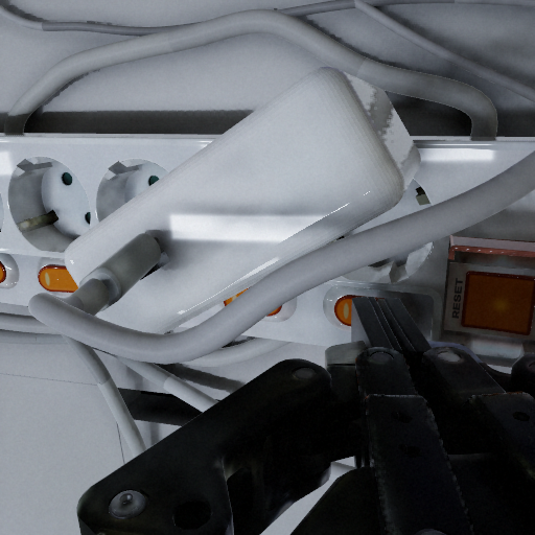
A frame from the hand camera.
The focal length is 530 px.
What's the camera depth reading for the power cord at [149, 47]?
21.5 centimeters
How much do the fingers need to go left or right to get in line with the power cord at [149, 47]?
Left 8.2 centimeters
You're looking through the wrist camera. How would you move to aim straight at pixel [36, 72]?
Left 14.2 centimeters; up 8.0 centimeters
Give the end-effector-frame move to pixel [382, 268], all three parts.
Right 0.7 centimeters; up 1.3 centimeters; forward 2.3 centimeters
Which way is pixel [7, 137], left or right of the gripper jaws?
Left
Suppose you drive the end effector forward by 3.1 centimeters. Would you still come up short of pixel [7, 137]?
Yes
